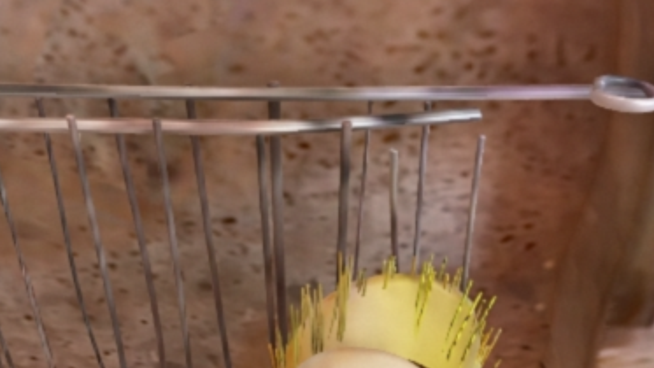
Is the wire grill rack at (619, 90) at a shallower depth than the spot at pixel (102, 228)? Yes
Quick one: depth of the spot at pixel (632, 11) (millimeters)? 200 mm
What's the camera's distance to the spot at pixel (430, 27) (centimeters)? 21.4 cm
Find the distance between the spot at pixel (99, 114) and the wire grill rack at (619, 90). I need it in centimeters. 14.7 cm
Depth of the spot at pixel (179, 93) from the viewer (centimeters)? 19.7 cm
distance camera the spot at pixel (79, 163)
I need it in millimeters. 194 mm
